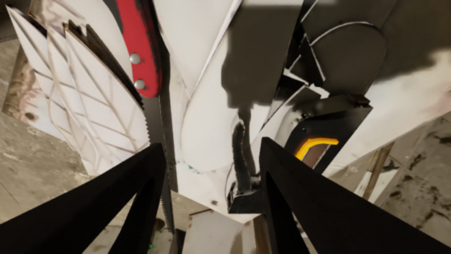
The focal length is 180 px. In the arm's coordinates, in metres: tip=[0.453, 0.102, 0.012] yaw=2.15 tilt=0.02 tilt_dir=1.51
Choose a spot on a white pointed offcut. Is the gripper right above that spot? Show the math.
White pointed offcut: pixel (87, 159)
Spot straight below the gripper: (216, 85)
Offset right in the picture ≈ -0.137 m
Offset up in the picture ≈ -0.081 m
Picture right, in the arm's axes = (cos(yaw), sin(yaw)) = (cos(2.15), sin(2.15)) = (-0.547, 0.837)
Picture up, in the arm's axes = (-sin(yaw), cos(yaw)) = (-0.837, -0.547)
Move = offset right × picture right + offset up × picture up = -0.137 × (-0.547, 0.837) + (-0.081) × (-0.837, -0.547) = (0.143, -0.070) m
Target = tip + move = (0.453, 0.102) + (0.143, -0.070) = (0.596, 0.032) m
Distance to move = √(0.143² + (-0.070)²) = 0.159 m
Lined up (within 0.02 m)? 0.159 ≥ 0.02, so no
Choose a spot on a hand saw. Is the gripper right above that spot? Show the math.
Hand saw: pixel (150, 74)
Spot straight below the gripper: (216, 85)
Offset right in the picture ≈ -0.048 m
Offset up in the picture ≈ 0.011 m
Picture right, in the arm's axes = (cos(yaw), sin(yaw)) = (cos(2.15), sin(2.15)) = (-0.547, 0.837)
Picture up, in the arm's axes = (-sin(yaw), cos(yaw)) = (-0.837, -0.547)
Move = offset right × picture right + offset up × picture up = -0.048 × (-0.547, 0.837) + 0.011 × (-0.837, -0.547) = (0.017, -0.046) m
Target = tip + move = (0.453, 0.102) + (0.017, -0.046) = (0.470, 0.056) m
Distance to move = √(0.017² + (-0.046)²) = 0.049 m
Lined up (within 0.02 m)? 0.049 ≥ 0.02, so no
